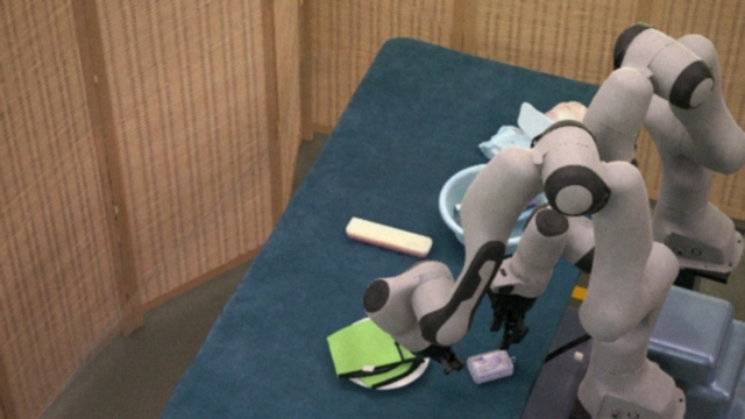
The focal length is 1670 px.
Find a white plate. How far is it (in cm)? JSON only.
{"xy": [423, 367], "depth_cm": 355.4}
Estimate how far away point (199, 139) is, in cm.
438.2
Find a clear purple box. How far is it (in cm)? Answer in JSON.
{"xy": [491, 363], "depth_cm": 355.4}
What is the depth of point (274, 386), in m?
3.540
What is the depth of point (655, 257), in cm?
326.9
